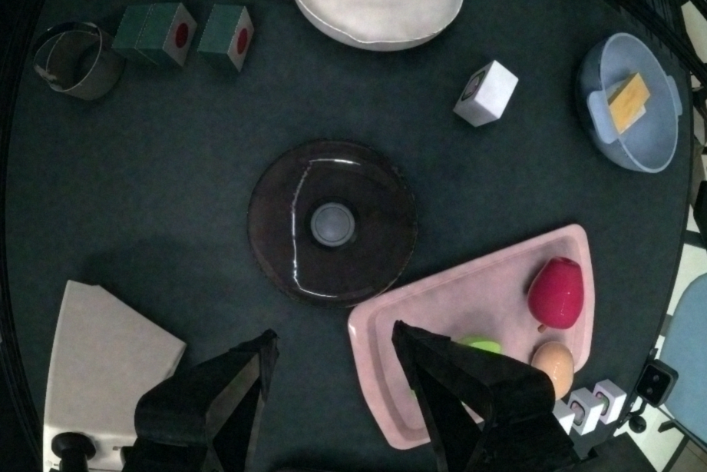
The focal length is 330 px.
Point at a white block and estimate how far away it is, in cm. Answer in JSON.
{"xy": [490, 84], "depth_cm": 16.8}
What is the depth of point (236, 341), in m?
0.24
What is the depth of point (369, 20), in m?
0.18
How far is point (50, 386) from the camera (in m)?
0.12
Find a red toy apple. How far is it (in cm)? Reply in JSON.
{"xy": [563, 300], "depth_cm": 19.0}
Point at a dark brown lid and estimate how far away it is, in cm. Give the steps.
Position in the image: (334, 254)
Opposite edges: (271, 162), (392, 283)
Size in pixels = √((392 - 271)² + (283 - 162)²) = 171 px
Physical size ≈ 11.1 cm
Depth = focal length · physical size / size in pixels = 330 · 11.1 / 171 = 21.4 cm
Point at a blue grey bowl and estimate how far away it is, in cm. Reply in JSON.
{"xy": [635, 150], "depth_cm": 20.1}
